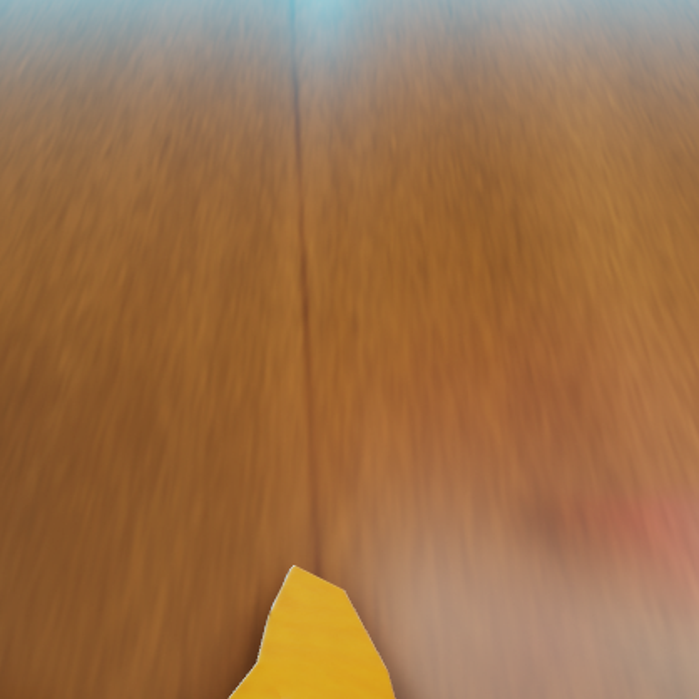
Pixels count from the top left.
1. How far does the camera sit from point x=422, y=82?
40.1 centimetres.
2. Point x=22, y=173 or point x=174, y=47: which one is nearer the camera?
Point x=22, y=173.
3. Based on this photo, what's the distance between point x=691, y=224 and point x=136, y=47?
20.9 centimetres.
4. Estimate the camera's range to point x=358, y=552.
23.7 centimetres.
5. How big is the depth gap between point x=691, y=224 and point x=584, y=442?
7.2 centimetres.
